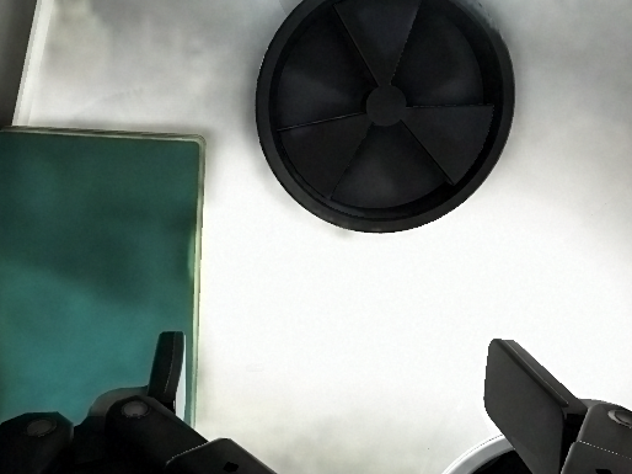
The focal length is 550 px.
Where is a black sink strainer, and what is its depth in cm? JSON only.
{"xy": [379, 120], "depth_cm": 18.9}
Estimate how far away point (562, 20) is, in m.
0.195
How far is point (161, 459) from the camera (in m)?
0.094
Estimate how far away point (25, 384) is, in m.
0.196
